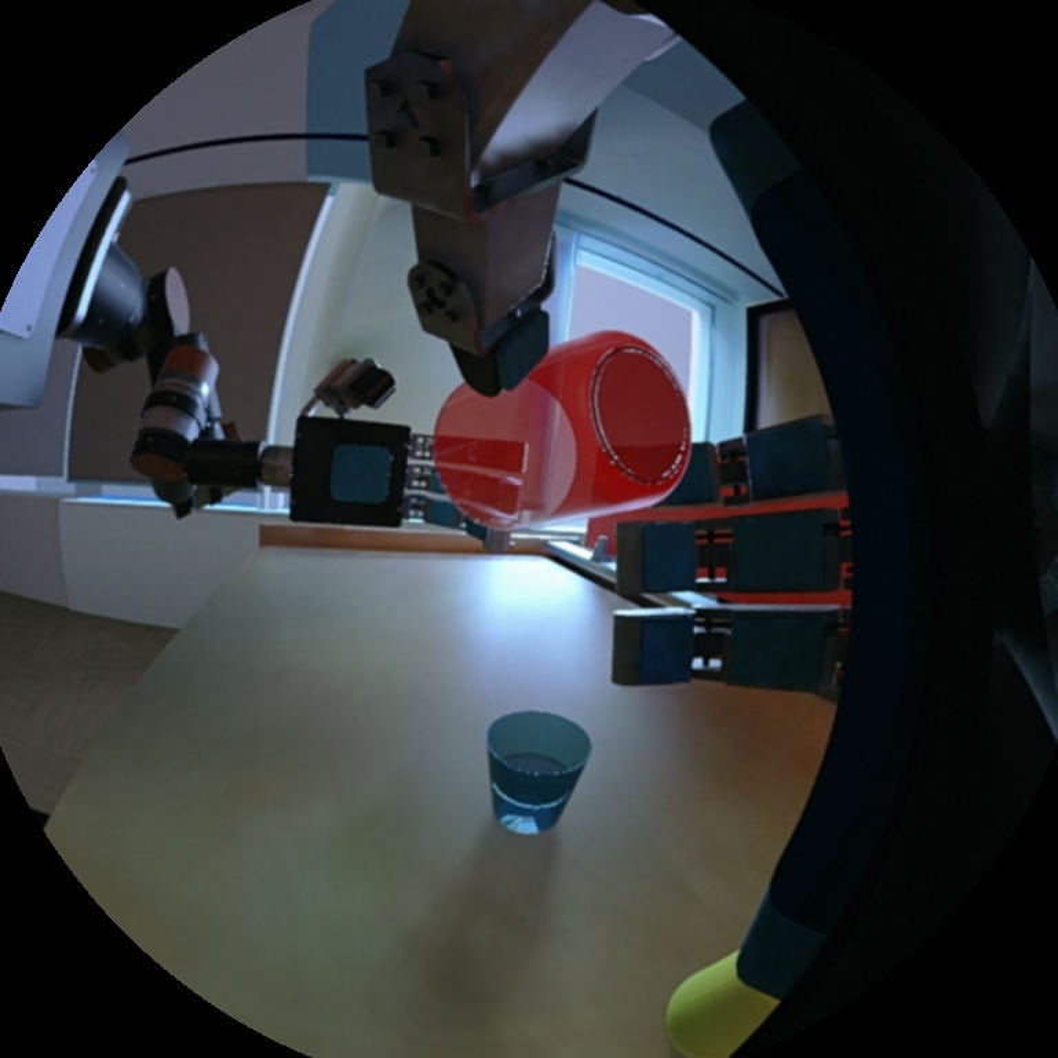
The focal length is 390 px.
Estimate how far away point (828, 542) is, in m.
0.096
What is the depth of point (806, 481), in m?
0.107
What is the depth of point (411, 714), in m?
0.390
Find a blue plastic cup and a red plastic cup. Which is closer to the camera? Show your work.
Blue plastic cup: pixel (548, 758), depth ~ 29.2 cm
Red plastic cup: pixel (584, 430), depth ~ 10.0 cm
Comparison: 10.0 < 29.2
Closer: red plastic cup
